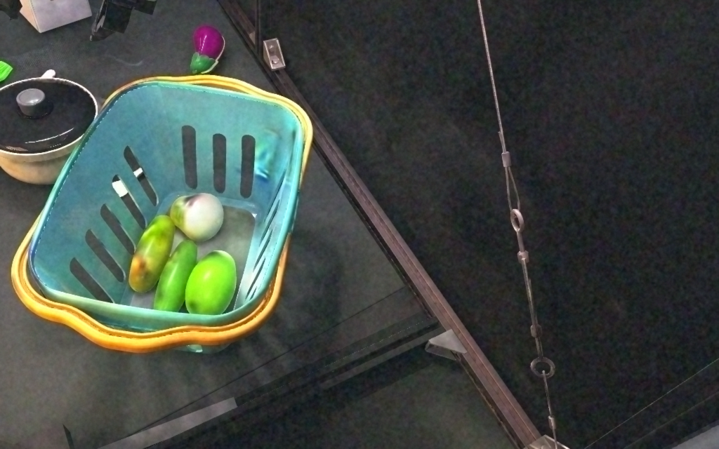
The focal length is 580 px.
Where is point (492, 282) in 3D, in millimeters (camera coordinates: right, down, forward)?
(116, 51, 506)

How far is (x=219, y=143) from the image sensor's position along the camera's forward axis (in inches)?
26.99

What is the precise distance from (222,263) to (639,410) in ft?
1.191

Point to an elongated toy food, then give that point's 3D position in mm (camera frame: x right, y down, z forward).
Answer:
(149,257), at (-198, 31, 545)

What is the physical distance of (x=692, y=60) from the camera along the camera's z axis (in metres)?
0.287

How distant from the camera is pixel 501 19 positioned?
39.2cm

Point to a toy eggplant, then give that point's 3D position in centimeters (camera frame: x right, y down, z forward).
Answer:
(203, 58), at (-19.7, -21.0, 73.3)

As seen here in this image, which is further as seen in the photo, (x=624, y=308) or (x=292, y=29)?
(x=292, y=29)

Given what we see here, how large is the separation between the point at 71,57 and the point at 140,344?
1.645 ft

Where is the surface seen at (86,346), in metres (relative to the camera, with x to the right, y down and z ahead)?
(-0.244, 0.110, 0.519)

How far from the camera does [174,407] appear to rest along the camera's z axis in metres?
0.498

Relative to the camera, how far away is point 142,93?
54.5cm

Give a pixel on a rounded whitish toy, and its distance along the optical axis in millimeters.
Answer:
(206, 210), 571 millimeters

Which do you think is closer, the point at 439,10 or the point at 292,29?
the point at 439,10

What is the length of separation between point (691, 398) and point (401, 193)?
331mm

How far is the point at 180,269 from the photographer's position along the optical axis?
1.785 feet

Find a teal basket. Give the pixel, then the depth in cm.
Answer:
[81, 194], 48.7 cm

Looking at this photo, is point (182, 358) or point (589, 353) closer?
point (589, 353)

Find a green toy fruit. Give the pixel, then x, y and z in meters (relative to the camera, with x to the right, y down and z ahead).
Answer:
[205,298], at (-0.138, 0.066, 0.518)

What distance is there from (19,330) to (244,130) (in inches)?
10.78

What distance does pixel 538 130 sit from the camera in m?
0.396

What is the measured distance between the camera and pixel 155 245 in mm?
553
